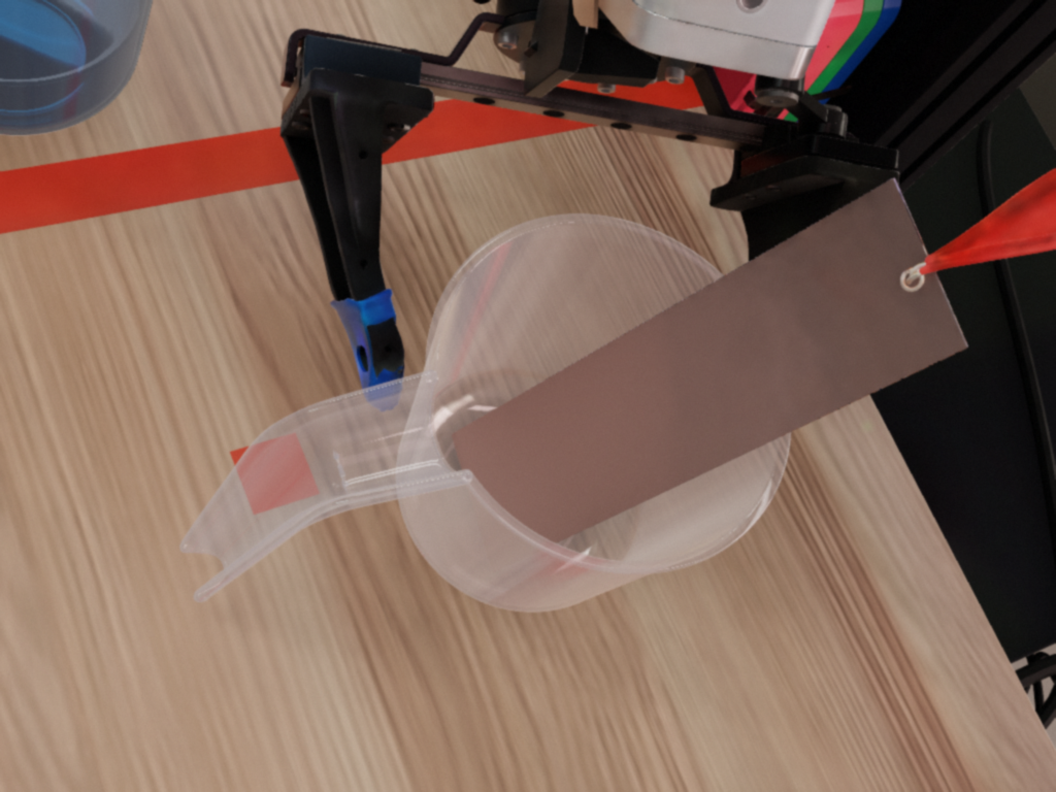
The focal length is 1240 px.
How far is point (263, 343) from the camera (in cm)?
36.9
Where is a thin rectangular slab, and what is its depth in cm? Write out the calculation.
Position in the image: (718, 405)
Opposite edges: (731, 271), (817, 419)
Apparent span = √((817 - 731)² + (419 - 271)²) = 171 px
Physical span ≈ 4.4 cm
Distance = focal length · physical span / apparent span = 1240 · 4.4 / 171 = 31.9 cm
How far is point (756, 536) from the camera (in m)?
0.397
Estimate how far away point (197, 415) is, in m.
0.353
